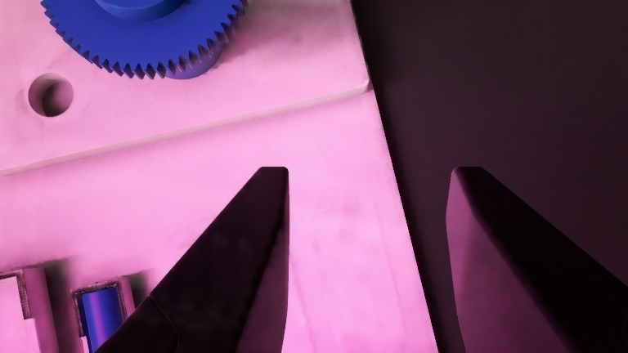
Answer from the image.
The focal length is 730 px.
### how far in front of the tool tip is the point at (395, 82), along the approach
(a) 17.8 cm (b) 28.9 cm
(a) 17.8 cm

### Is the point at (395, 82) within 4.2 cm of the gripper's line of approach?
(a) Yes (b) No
(b) No

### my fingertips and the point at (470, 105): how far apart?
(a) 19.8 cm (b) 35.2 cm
(a) 19.8 cm

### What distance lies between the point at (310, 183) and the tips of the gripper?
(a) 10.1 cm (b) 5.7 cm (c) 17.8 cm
(c) 17.8 cm

